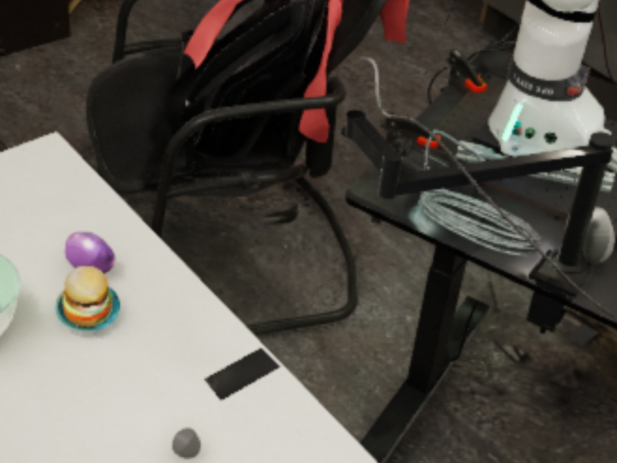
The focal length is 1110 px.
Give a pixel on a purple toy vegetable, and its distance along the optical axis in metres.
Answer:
(87,255), 1.675 metres

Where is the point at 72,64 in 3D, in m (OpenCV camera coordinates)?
(-0.744, -0.525, 3.501)

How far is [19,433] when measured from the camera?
1.48 meters

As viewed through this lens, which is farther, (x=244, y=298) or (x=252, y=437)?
(x=244, y=298)

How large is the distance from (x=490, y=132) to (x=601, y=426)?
0.96 meters

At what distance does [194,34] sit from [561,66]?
1.01 m

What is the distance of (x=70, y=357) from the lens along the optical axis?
1.59 meters

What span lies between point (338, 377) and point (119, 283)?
3.387 ft

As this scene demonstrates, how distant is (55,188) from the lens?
1.86 meters

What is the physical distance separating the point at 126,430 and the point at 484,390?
1327mm

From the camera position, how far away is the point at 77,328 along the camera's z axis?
63.27 inches

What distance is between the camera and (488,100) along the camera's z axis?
2.09 m

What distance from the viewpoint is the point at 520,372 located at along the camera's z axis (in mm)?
2695

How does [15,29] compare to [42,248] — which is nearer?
[42,248]

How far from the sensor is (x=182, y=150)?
8.066ft

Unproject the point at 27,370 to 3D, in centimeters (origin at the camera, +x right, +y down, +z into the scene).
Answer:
(-40.0, 19.7, 156.4)

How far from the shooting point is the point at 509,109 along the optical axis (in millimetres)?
1910

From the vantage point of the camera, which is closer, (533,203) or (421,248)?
(533,203)
